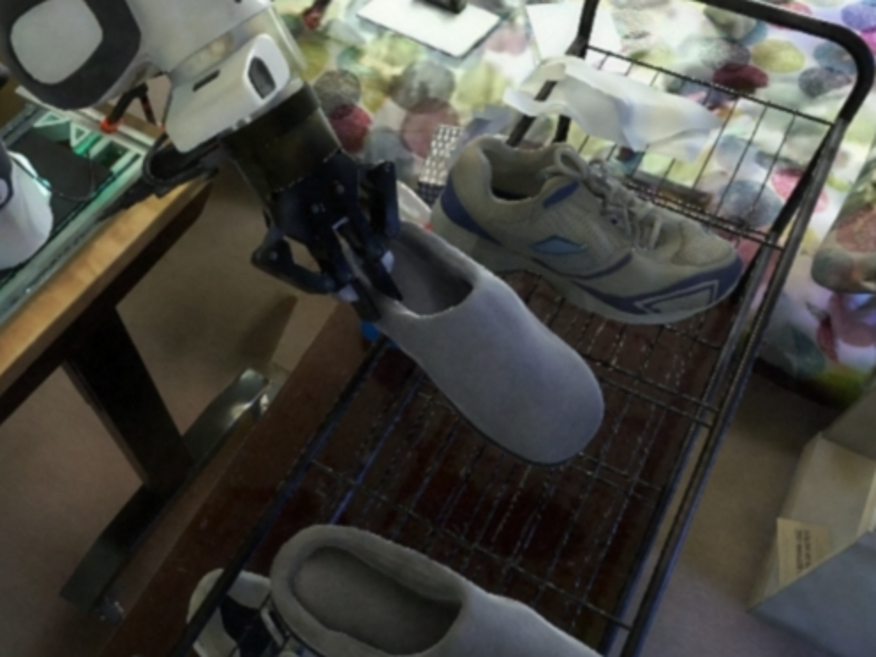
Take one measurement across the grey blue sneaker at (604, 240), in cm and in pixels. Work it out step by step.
Physical size ≈ 25.6 cm
Edges: (449, 171), (725, 295)
Size in pixels = √((725 - 449)² + (295 - 171)²) = 303 px
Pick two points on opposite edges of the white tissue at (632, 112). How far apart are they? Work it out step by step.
Physical size ≈ 19.9 cm
Edges: (529, 78), (708, 138)
Size in pixels = √((708 - 529)² + (138 - 78)²) = 189 px
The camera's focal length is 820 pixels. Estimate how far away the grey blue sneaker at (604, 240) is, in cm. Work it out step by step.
Distance from the camera = focal length · physical size / size in pixels = 820 · 25.6 / 303 = 69.3 cm
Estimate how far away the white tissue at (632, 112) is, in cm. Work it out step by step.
Distance from the camera = focal length · physical size / size in pixels = 820 · 19.9 / 189 = 86.3 cm
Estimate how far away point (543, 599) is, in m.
0.927
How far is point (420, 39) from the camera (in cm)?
196.3
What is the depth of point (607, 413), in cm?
104.3
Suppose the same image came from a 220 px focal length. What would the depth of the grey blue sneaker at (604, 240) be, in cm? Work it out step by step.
Distance from the camera = focal length · physical size / size in pixels = 220 · 25.6 / 303 = 18.6 cm
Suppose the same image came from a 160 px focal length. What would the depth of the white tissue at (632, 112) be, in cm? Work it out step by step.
Distance from the camera = focal length · physical size / size in pixels = 160 · 19.9 / 189 = 16.8 cm
